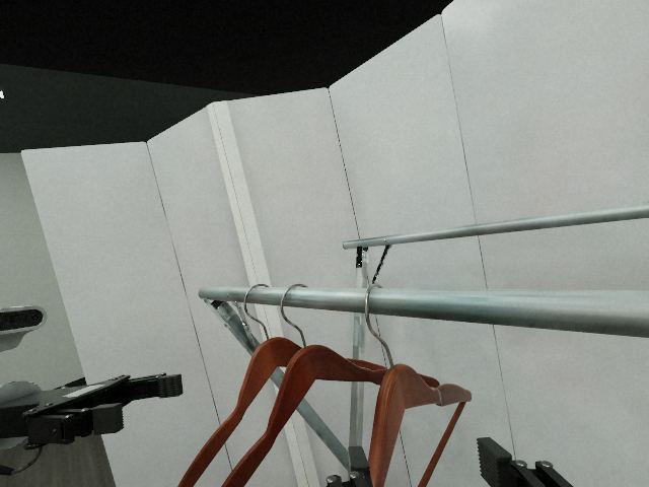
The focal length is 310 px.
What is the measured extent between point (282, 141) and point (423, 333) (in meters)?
0.845

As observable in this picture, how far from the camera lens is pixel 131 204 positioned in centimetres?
125.8

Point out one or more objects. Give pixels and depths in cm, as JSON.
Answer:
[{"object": "brown wooden hanger", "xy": [403, 388], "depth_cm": 31.4}, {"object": "metal clothes rack", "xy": [568, 310], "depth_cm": 18.9}]

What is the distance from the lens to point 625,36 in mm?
567

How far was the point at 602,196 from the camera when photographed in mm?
642

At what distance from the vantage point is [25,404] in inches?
10.22

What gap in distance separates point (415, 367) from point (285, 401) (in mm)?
867

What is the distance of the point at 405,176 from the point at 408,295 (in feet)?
2.663

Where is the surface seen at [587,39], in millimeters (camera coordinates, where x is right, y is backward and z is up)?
(516, -610, 400)

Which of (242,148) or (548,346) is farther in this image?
(242,148)

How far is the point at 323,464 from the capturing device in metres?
1.184

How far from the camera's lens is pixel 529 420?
86.0 cm

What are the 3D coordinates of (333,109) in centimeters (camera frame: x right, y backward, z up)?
(3.2, -117.3, 50.6)

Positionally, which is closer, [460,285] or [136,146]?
[460,285]

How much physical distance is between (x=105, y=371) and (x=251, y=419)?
1.938ft

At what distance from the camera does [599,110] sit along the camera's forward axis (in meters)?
0.618

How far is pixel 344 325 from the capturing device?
1195 millimetres

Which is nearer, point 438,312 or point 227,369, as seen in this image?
point 438,312
